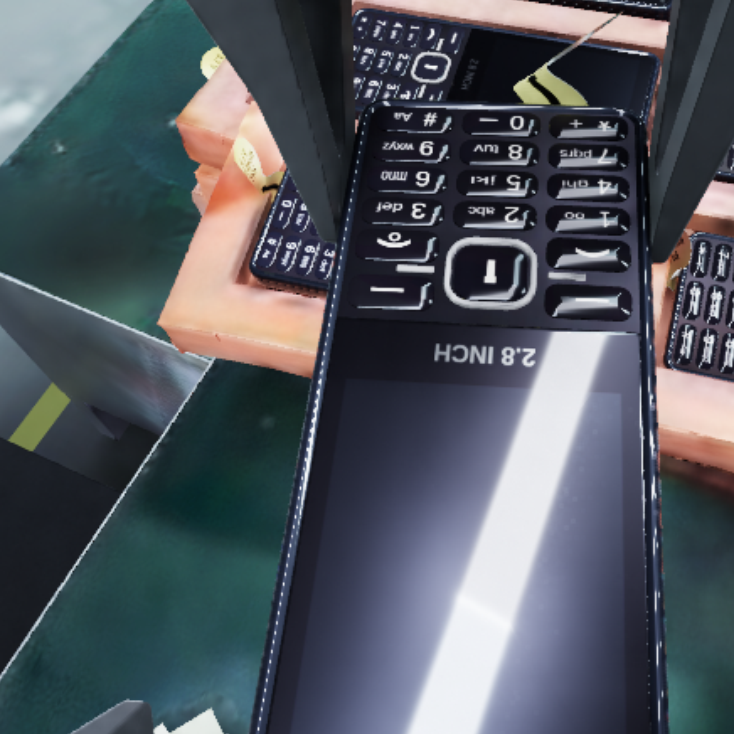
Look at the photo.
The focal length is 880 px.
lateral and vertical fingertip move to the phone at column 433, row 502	0.7 centimeters to the left, then 1.5 centimeters up.
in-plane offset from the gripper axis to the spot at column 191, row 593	13.3 centimeters to the left, then 14.7 centimeters down.
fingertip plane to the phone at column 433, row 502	3.4 centimeters.
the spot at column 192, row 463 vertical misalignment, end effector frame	11.0 centimeters down.
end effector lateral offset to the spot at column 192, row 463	14.4 centimeters to the left.
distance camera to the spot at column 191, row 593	37.5 centimeters.
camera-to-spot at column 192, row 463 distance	40.5 centimeters.
